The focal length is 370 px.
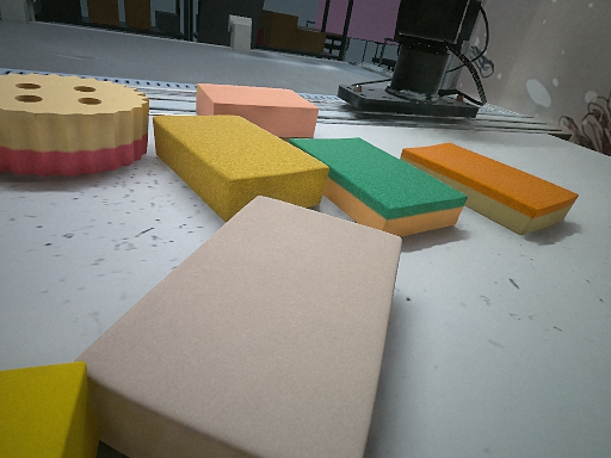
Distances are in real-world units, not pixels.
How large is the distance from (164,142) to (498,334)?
218 millimetres

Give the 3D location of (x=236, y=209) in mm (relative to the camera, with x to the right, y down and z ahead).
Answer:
(-36, -10, 195)

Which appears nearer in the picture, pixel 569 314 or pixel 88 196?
pixel 569 314

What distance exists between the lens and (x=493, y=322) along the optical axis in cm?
16.4

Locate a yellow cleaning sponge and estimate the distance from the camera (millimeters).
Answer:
(271,166), 208 millimeters

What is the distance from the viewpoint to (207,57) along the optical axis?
2.411ft

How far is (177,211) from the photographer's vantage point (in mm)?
202

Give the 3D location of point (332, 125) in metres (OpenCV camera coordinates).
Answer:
(0.030, -0.116, 0.417)

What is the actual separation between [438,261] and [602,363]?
0.259 feet

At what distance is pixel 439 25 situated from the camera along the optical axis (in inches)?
16.63

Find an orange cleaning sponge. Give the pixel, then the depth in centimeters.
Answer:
[528,212], 23.9 centimeters

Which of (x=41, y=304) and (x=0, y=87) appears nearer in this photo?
(x=41, y=304)

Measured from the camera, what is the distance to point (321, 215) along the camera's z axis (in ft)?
0.551

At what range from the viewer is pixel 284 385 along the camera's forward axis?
0.089 metres

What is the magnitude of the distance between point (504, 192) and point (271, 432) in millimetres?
232

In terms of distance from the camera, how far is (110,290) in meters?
0.143

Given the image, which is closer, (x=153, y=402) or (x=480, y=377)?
(x=153, y=402)

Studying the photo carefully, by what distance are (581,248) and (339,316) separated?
21.6 centimetres

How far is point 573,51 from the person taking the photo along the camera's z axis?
0.613 m
